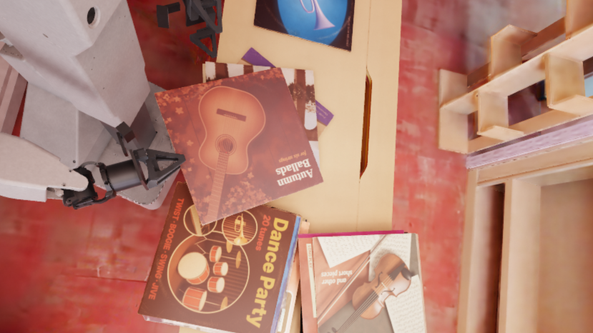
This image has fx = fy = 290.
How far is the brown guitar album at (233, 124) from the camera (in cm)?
68.5
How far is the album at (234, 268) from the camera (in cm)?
70.1
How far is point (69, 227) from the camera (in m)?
1.36
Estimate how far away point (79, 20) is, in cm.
39.8
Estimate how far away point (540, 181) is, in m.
1.58
